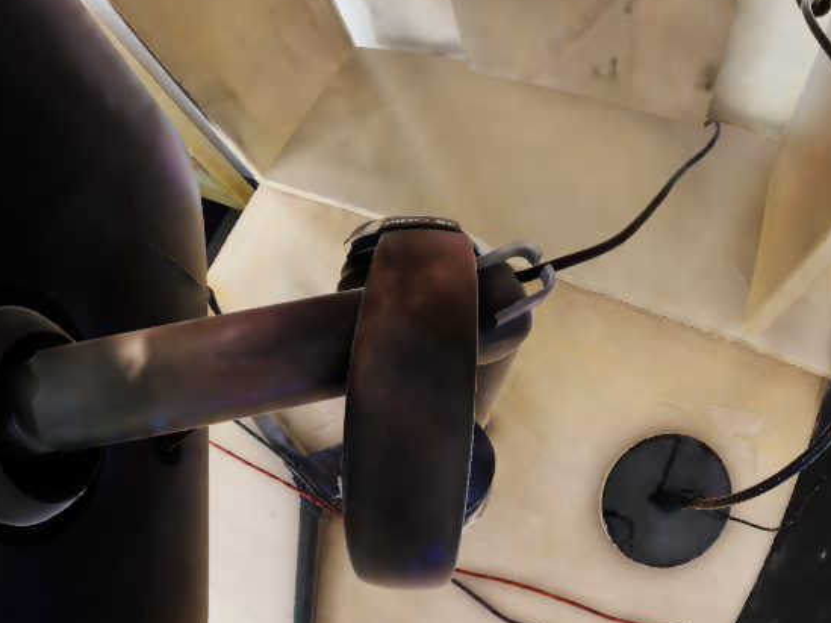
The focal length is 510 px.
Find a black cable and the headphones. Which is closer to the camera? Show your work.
Black cable: pixel (571, 259), depth ≈ 23.7 cm
Headphones: pixel (398, 377), depth ≈ 17.3 cm
Comparison: 17.3 < 23.7
Closer: headphones
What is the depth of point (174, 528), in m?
0.29
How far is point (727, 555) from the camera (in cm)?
36.2
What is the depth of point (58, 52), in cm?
23.3
